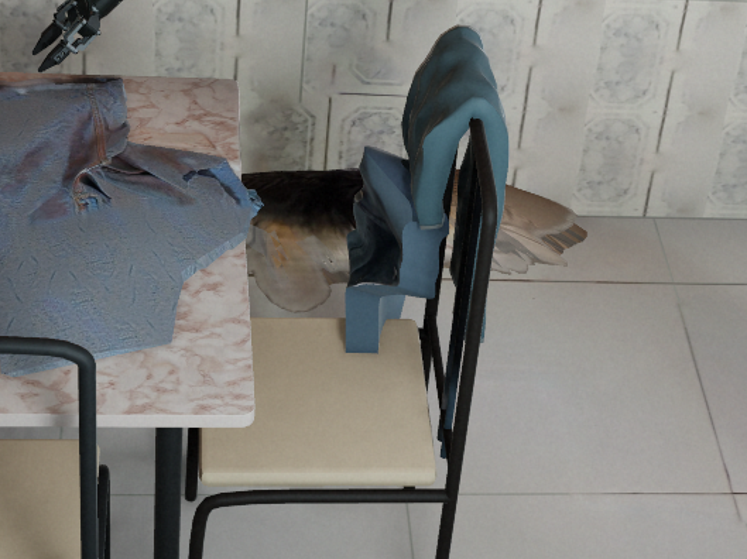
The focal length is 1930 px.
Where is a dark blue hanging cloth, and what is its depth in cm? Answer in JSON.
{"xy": [407, 250], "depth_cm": 298.4}
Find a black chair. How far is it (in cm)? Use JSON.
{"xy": [359, 397], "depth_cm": 306.1}
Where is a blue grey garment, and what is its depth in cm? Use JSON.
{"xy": [122, 251], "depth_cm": 275.7}
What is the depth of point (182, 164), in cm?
294.5
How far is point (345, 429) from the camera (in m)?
2.998
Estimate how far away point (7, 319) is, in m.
2.616
